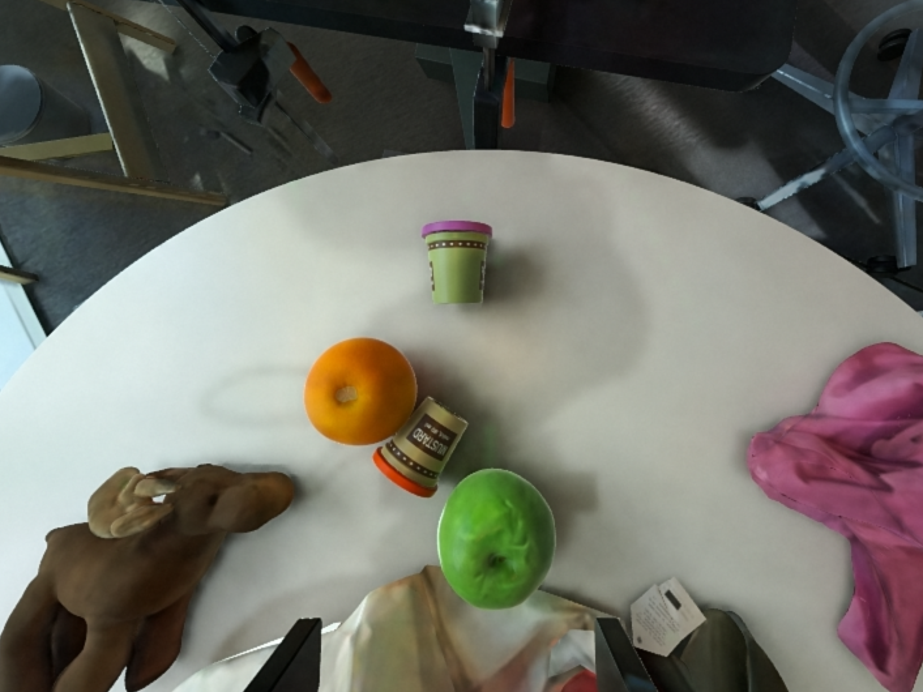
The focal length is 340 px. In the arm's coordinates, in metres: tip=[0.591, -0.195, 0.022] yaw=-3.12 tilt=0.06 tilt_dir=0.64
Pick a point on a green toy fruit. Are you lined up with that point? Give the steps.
Green toy fruit: at (513, 522)
Where the gripper would land: (479, 507)
Gap right in the image ≈ 0.020 m
Gap up in the image ≈ -0.006 m
Image right, in the arm's axes = (cos(yaw), sin(yaw)) = (cos(-3.12), sin(-3.12)) = (-1.000, -0.022)
Image up, in the arm's axes = (-sin(yaw), cos(yaw)) = (0.022, -1.000)
Move = gap right * image right + gap up * image up = 0.020 * (-1.000, -0.022) + (-0.006) * (0.022, -1.000) = (-0.020, 0.006) m
Target = tip + move = (0.591, -0.195) + (-0.020, 0.006) = (0.571, -0.189) m
Length of the move = sqrt((-0.020)^2 + 0.006^2) = 0.021 m
Lined up (within 0.02 m)? 0.021 >= 0.02, so no
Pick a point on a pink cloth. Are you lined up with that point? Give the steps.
Pink cloth: at (883, 439)
Where the gripper would land: (479, 507)
Gap right in the image ≈ 0.266 m
Gap up in the image ≈ 0.035 m
Image right, in the arm's axes = (cos(yaw), sin(yaw)) = (cos(-3.12), sin(-3.12)) = (-1.000, -0.022)
Image up, in the arm's axes = (-sin(yaw), cos(yaw)) = (0.022, -1.000)
Move = gap right * image right + gap up * image up = 0.266 * (-1.000, -0.022) + 0.035 * (0.022, -1.000) = (-0.265, -0.041) m
Target = tip + move = (0.591, -0.195) + (-0.265, -0.041) = (0.326, -0.236) m
Length of the move = sqrt((-0.265)^2 + (-0.041)^2) = 0.268 m
Lined up (within 0.02 m)? 0.268 >= 0.02, so no
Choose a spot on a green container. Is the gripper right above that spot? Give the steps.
Green container: at (458, 263)
Where the gripper would land: (479, 507)
Gap right in the image ≈ -0.016 m
Gap up in the image ≈ 0.153 m
Image right, in the arm's axes = (cos(yaw), sin(yaw)) = (cos(-3.12), sin(-3.12)) = (-1.000, -0.022)
Image up, in the arm's axes = (-sin(yaw), cos(yaw)) = (0.022, -1.000)
Move = gap right * image right + gap up * image up = -0.016 * (-1.000, -0.022) + 0.153 * (0.022, -1.000) = (0.019, -0.153) m
Target = tip + move = (0.591, -0.195) + (0.019, -0.153) = (0.610, -0.348) m
Length of the move = sqrt(0.019^2 + (-0.153)^2) = 0.154 m
Lined up (within 0.02 m)? 0.154 >= 0.02, so no
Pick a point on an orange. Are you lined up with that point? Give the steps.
Orange: at (340, 401)
Where the gripper would land: (479, 507)
Gap right in the image ≈ -0.089 m
Gap up in the image ≈ 0.061 m
Image right, in the arm's axes = (cos(yaw), sin(yaw)) = (cos(-3.12), sin(-3.12)) = (-1.000, -0.022)
Image up, in the arm's axes = (-sin(yaw), cos(yaw)) = (0.022, -1.000)
Move = gap right * image right + gap up * image up = -0.089 * (-1.000, -0.022) + 0.061 * (0.022, -1.000) = (0.090, -0.059) m
Target = tip + move = (0.591, -0.195) + (0.090, -0.059) = (0.681, -0.254) m
Length of the move = sqrt(0.090^2 + (-0.059)^2) = 0.108 m
Lined up (within 0.02 m)? 0.108 >= 0.02, so no
